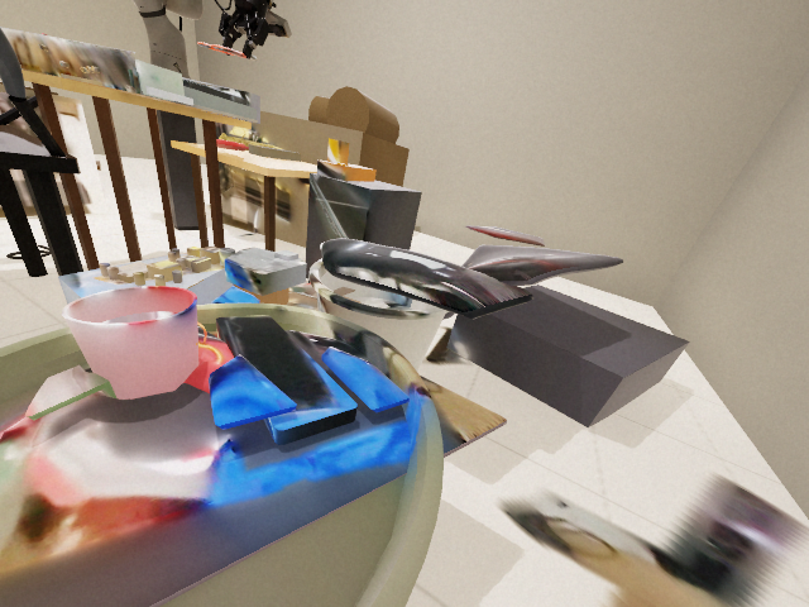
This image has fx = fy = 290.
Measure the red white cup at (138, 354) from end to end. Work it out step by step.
Real size ≈ 12.3 cm
Edge pixels: (126, 288), (146, 395)
Apparent size = sqrt((146 - 126)^2 + (395 - 288)^2) = 109 px
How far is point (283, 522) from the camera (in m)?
0.231
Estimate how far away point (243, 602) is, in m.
0.192
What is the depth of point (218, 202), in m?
0.811
